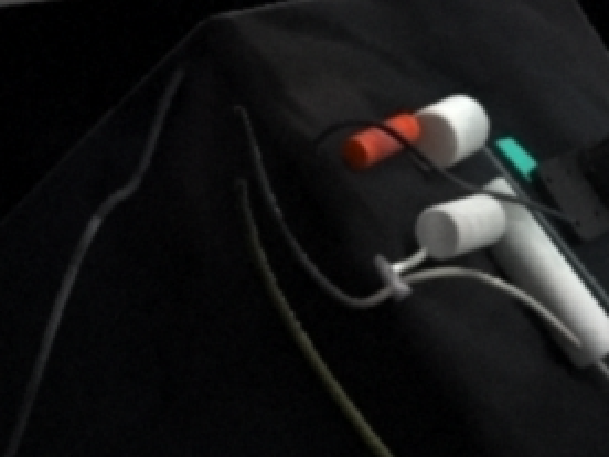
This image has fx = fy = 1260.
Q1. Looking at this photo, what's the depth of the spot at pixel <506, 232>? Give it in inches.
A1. about 33.9 inches

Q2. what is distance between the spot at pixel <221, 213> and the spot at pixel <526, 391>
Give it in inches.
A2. about 9.1 inches

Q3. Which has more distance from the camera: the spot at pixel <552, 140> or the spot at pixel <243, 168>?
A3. the spot at pixel <552, 140>

